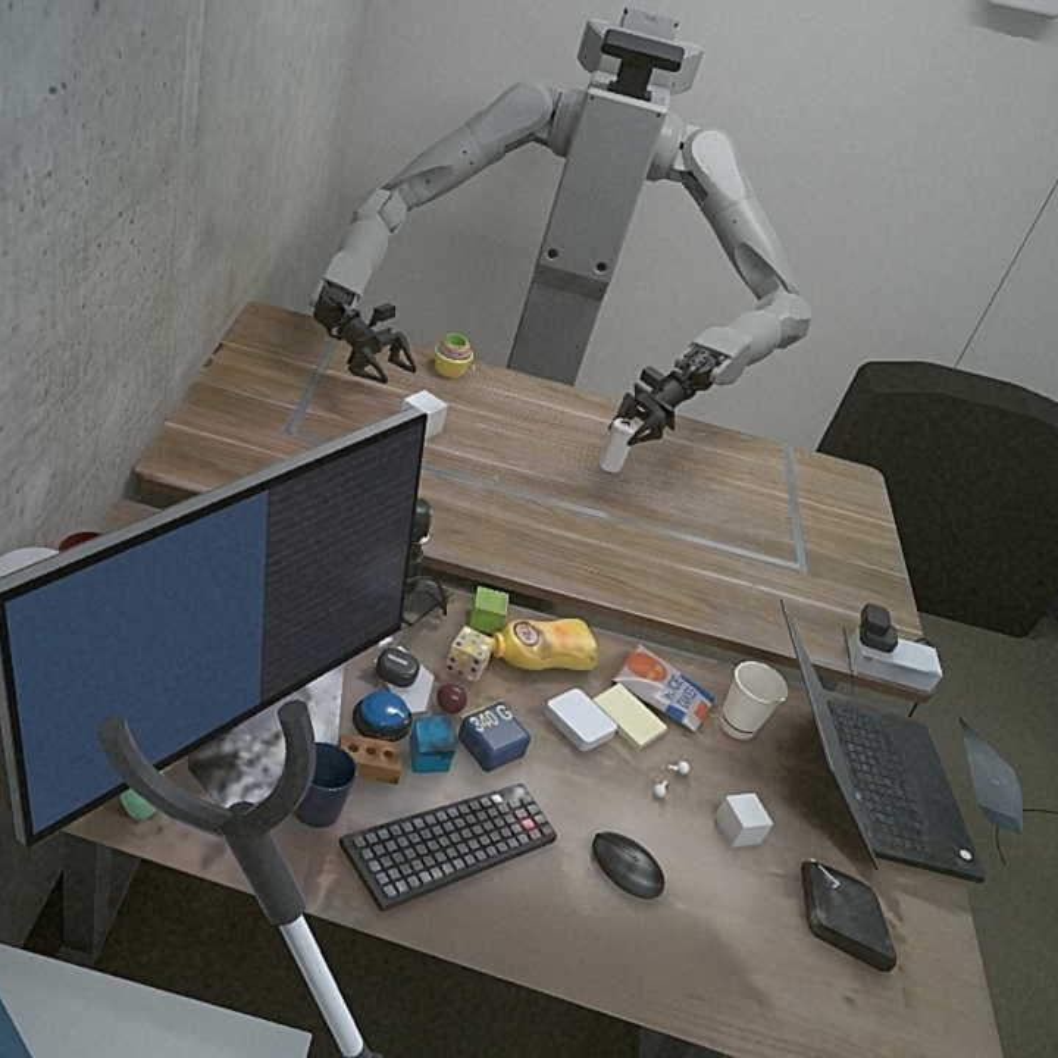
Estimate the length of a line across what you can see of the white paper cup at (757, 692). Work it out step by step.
True size ≈ 12.5 cm
Edge pixels: (743, 738), (766, 665)
Apparent size = √((766 - 743)² + (738 - 665)²) = 77 px
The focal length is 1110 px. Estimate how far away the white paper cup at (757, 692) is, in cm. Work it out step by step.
Distance = focal length · true size / apparent size = 1110 · 12.5 / 77 = 180.2 cm
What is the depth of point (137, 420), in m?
1.99
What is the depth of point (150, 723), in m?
1.37
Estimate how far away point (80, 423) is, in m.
1.71
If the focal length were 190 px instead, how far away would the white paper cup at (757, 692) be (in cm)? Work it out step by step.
Distance = focal length · true size / apparent size = 190 · 12.5 / 77 = 30.8 cm
